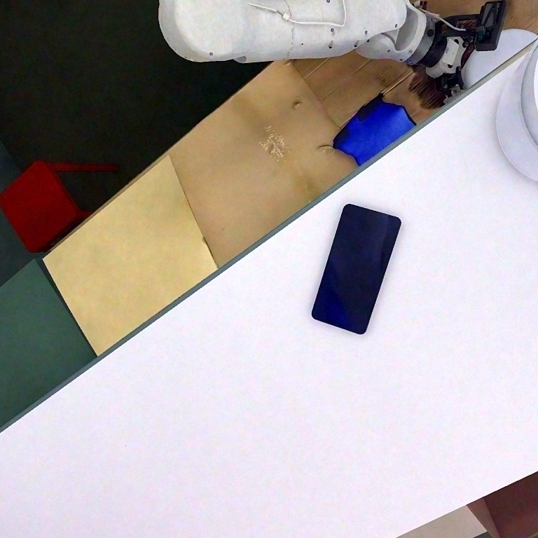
Q1. Can I get the width of the black phone at pixel (356,233) (centimetres)? Roughly is fine.
A1. 7

Q2. How long is the black phone at pixel (356,233), as best you can tell (centimetres)? Roughly is fine.
A2. 15

Q3. Between the red stool at pixel (38,193) and the black phone at pixel (356,233), which is nearer the lens?
A3. black phone

